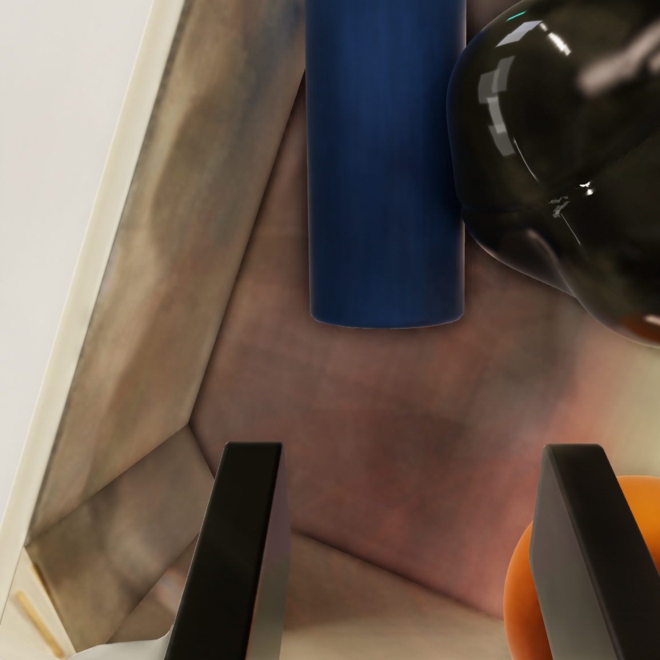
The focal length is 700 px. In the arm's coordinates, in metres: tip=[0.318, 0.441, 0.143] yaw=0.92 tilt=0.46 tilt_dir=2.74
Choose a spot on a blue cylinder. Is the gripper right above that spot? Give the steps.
Blue cylinder: pixel (370, 96)
Going straight down, the gripper lands at: (424, 411)
Error right in the image ≈ -0.008 m
Error up in the image ≈ 0.058 m
Image right, in the arm's axes = (cos(yaw), sin(yaw)) = (cos(0.92), sin(0.92)) = (0.606, 0.796)
Image up, in the arm's axes = (-sin(yaw), cos(yaw)) = (-0.796, 0.606)
Move = error right · image right + error up · image up = -0.008 · (0.606, 0.796) + 0.058 · (-0.796, 0.606) = (-0.051, 0.029) m
Target = tip + move = (0.318, 0.441) + (-0.051, 0.029) = (0.267, 0.470) m
Distance to move = √((-0.051)² + 0.029²) = 0.059 m
Lined up (within 0.02 m)? 0.059 ≥ 0.02, so no
